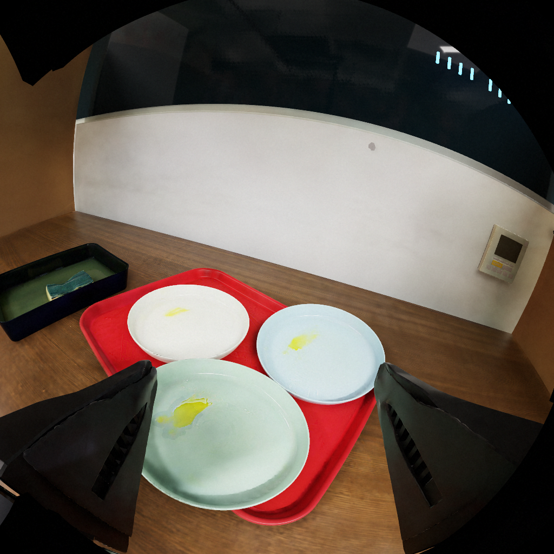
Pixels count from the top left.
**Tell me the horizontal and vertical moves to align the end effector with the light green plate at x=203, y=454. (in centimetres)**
left: 6.3, down: 14.9

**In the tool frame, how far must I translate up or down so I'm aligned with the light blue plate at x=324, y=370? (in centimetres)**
down: 17.0

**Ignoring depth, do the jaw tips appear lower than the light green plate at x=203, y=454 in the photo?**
no

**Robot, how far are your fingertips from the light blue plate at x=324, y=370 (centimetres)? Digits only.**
25.9

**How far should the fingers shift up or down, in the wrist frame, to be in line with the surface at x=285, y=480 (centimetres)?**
down: 15.9

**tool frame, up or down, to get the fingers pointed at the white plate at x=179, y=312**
down

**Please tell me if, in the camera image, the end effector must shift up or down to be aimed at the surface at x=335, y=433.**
down

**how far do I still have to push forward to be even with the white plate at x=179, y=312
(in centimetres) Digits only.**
26.8

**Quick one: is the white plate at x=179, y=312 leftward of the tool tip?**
yes

